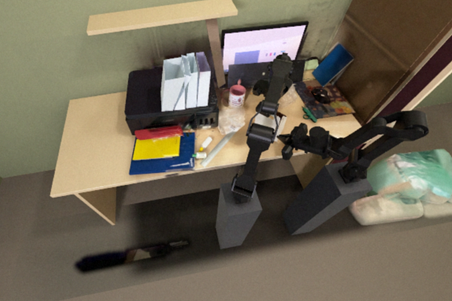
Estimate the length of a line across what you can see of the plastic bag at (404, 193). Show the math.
Real span ≈ 45.7 cm
Edges: (399, 153), (408, 219)
Span in pixels = √((408 - 399)² + (219 - 153)²) = 67 px
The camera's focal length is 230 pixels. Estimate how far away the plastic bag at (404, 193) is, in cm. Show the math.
Depth = focal length × real span / span in pixels = 230 × 45.7 / 67 = 156.9 cm
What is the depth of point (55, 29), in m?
1.055
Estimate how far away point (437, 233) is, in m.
1.517
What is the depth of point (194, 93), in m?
1.001
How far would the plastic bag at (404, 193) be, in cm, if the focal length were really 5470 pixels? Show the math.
Depth = focal length × real span / span in pixels = 5470 × 45.7 / 67 = 3731.0 cm
